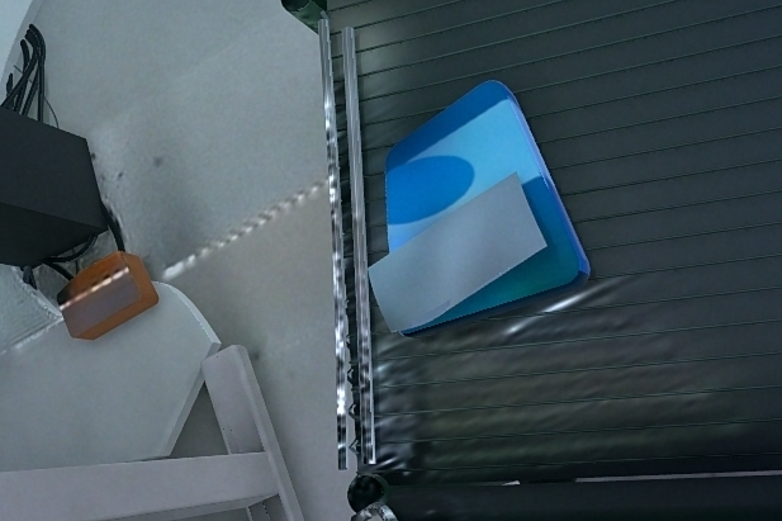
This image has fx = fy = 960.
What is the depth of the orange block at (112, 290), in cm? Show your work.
Physical size ≈ 12.4 cm
Edges: (63, 319), (146, 271)
Size in pixels = √((146 − 63)² + (319 − 271)²) = 96 px
Depth = focal length × physical size / size in pixels = 960 × 12.4 / 96 = 124.0 cm
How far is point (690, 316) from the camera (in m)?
0.520
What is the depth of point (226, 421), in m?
1.132
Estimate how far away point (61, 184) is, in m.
1.234
